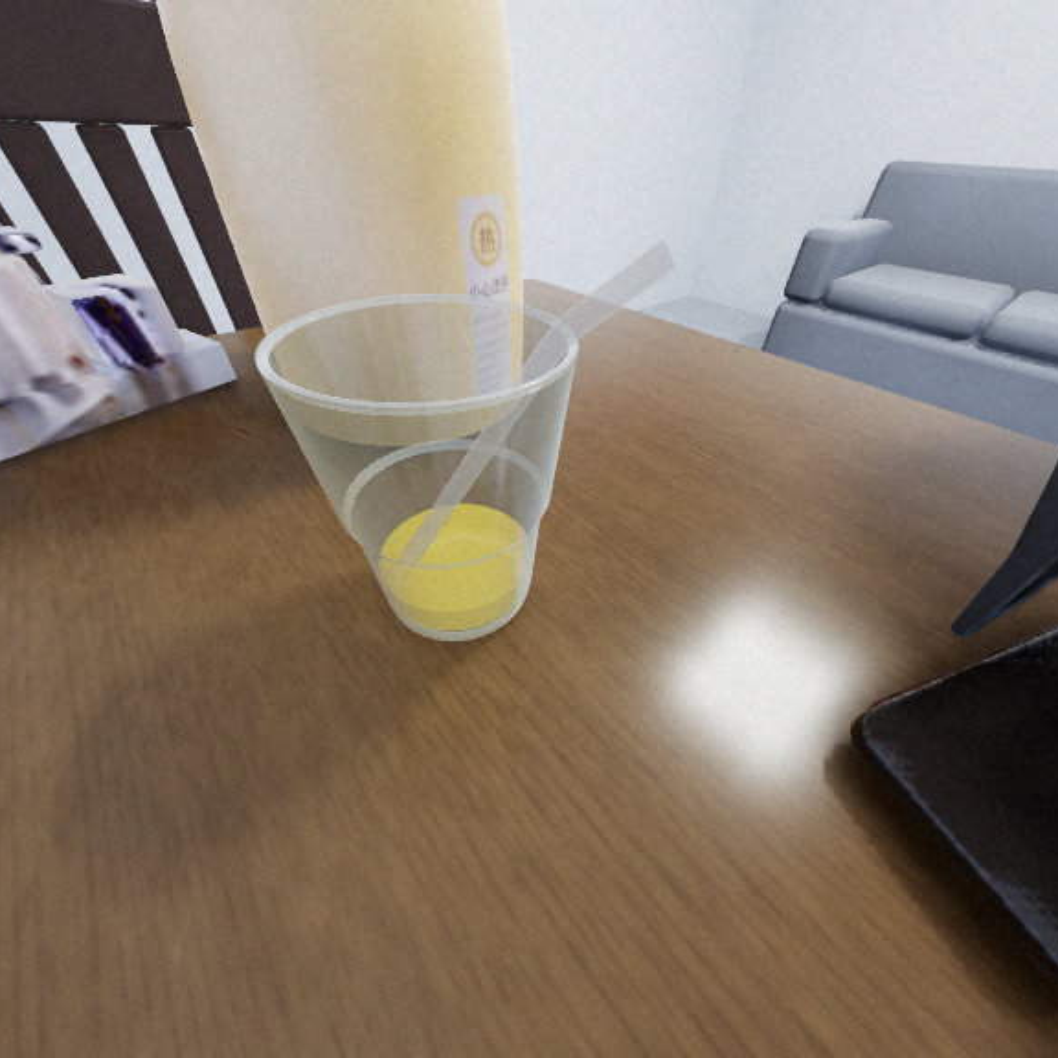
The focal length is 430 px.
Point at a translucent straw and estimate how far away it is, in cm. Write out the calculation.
Pixel: (630, 276)
Endpoints: (520, 372), (668, 251)
Size in pixels = sqrt((668 - 520)^2 + (372 - 251)^2) = 191 px
Real size ≈ 4.5 cm
Distance = focal length * real size / size in pixels = 430 * 4.5 / 191 = 10.1 cm
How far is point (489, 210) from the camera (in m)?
0.21
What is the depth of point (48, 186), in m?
0.36
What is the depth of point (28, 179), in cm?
35.5
